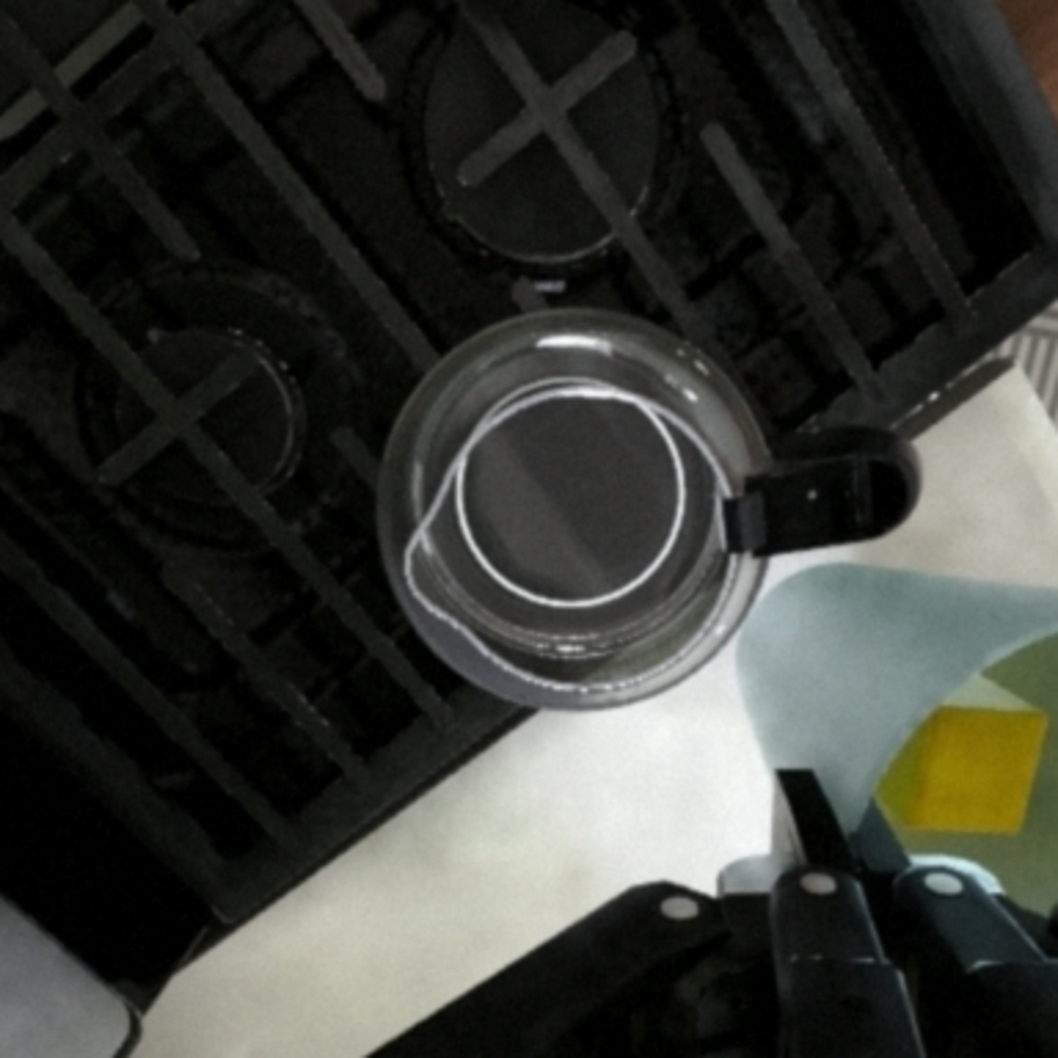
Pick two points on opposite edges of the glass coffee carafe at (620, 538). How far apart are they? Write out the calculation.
Physical size ≈ 13.5 cm
Opposite edges: (544, 707), (705, 355)
Size in the image = √((705 − 544)² + (707 − 355)²) = 387 px
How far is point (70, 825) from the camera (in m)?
0.461
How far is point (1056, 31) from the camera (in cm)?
125.1
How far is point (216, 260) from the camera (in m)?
0.453
